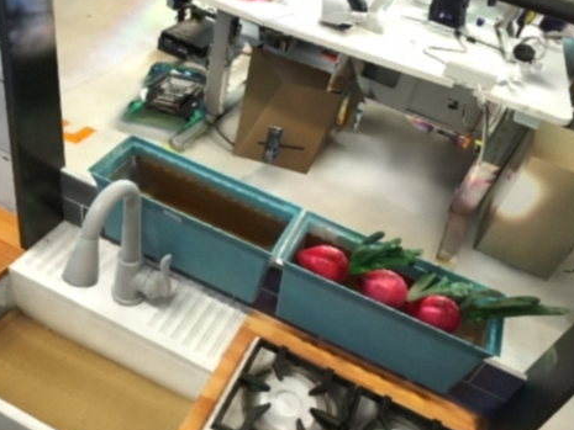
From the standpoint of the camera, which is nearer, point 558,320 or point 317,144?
point 558,320

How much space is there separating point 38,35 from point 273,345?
18.51 inches

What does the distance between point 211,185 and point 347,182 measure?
138.5cm

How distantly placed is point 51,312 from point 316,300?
1.280 ft

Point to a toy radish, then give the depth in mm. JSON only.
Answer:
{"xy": [446, 308], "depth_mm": 595}

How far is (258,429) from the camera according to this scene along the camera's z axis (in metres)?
0.596

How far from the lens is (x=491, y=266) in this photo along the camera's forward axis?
1.843 m

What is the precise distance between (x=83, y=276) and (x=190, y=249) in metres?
0.155

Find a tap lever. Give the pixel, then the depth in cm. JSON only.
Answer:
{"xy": [154, 287], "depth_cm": 66.6}

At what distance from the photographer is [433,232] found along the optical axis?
192.0 centimetres

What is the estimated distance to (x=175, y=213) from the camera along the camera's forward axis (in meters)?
0.624

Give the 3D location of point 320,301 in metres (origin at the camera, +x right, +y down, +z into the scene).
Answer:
(0.040, 0.104, 0.627)

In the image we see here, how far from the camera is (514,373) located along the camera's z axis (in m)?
0.635

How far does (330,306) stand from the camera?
626 mm

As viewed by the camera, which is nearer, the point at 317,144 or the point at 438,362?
the point at 438,362

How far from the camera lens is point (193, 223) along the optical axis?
2.049 ft

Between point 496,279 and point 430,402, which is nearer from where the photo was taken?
point 430,402

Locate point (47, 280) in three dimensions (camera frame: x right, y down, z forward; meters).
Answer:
(-0.330, 0.090, 0.701)

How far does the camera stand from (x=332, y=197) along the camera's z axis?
194.5cm
